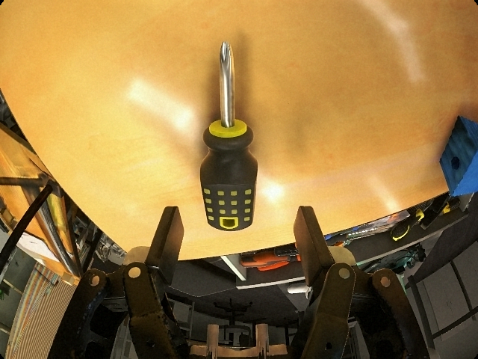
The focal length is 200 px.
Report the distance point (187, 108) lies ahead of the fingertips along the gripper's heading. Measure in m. 0.022 meters
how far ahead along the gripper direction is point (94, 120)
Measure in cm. 2.2 centimeters
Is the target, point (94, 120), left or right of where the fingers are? left
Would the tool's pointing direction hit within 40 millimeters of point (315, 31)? no
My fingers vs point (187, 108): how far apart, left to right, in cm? 2.7 centimeters to the left
